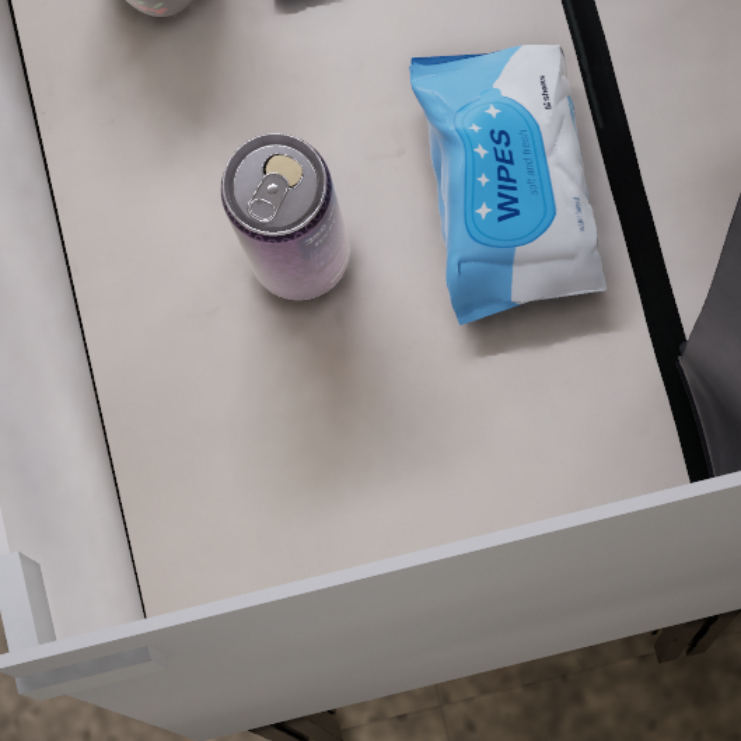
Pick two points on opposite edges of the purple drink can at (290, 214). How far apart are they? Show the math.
Actual size ≈ 5.6 cm
Opposite edges: (238, 239), (336, 193)
Size in the image = √((336 − 238)² + (239 − 193)²) = 108 px
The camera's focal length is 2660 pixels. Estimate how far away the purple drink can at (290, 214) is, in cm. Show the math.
Distance = focal length × actual size ÷ size in the image = 2660 × 5.6 ÷ 108 = 137.9 cm
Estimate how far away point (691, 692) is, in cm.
220.2
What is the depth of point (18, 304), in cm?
126.4
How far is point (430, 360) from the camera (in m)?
1.46
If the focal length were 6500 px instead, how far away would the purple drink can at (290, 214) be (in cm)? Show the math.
Distance = focal length × actual size ÷ size in the image = 6500 × 5.6 ÷ 108 = 337.0 cm
